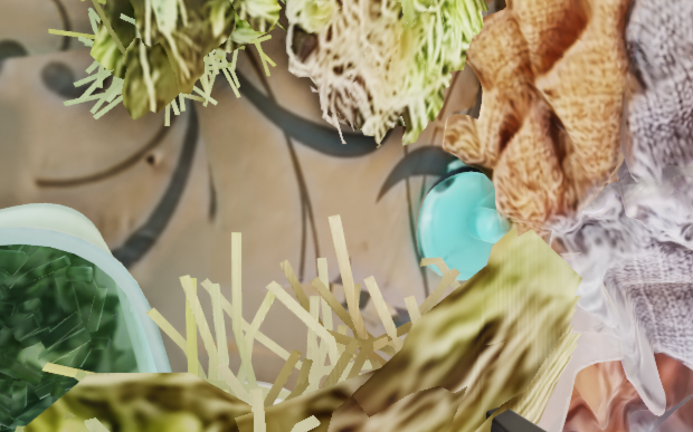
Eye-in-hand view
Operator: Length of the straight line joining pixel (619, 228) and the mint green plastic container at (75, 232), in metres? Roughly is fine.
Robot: 0.24 metres.
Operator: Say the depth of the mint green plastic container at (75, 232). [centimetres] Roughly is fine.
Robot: 16 centimetres.
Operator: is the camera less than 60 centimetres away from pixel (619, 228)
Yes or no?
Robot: Yes.
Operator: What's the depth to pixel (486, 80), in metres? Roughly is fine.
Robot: 0.31 metres.
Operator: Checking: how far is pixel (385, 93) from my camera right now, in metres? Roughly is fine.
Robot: 0.26 metres.
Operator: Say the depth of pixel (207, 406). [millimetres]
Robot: 76 millimetres.
